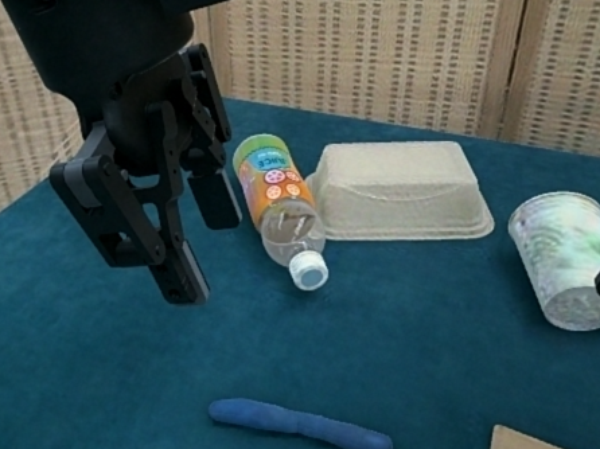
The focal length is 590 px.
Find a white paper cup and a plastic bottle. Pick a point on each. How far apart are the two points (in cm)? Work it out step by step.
White paper cup: at (569, 261), depth: about 44.3 cm
Plastic bottle: at (257, 170), depth: about 58.1 cm
Difference in the image plane: about 23.8 cm
Depth difference = 58.1 - 44.3 = 13.8 cm
Distance = sqrt(difference in the image plane^2 + depth difference^2) = sqrt(23.8^2 + 13.8^2) = 27.5 cm
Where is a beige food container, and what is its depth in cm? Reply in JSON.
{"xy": [388, 179], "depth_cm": 56.3}
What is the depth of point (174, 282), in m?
0.28
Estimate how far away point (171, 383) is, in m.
0.44
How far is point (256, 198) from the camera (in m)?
0.55
